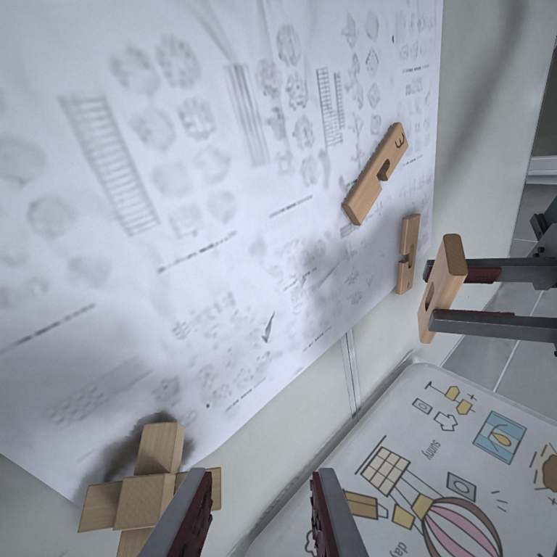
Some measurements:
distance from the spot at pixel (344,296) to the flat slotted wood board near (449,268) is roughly 13 centimetres
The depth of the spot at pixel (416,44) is 24 centimetres.
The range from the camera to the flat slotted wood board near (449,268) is 14 centimetres.
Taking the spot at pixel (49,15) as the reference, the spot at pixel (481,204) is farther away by 35 centimetres.
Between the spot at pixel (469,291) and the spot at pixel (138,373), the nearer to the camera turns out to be the spot at pixel (138,373).
